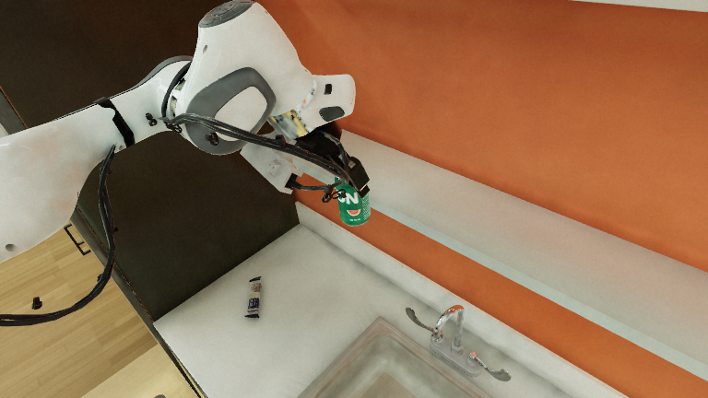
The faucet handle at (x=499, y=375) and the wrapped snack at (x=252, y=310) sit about seven hundred twenty-one millimetres from each other.
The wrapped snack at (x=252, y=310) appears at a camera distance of one thousand two hundred thirty millimetres.
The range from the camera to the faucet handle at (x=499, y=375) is nine hundred forty-seven millimetres.
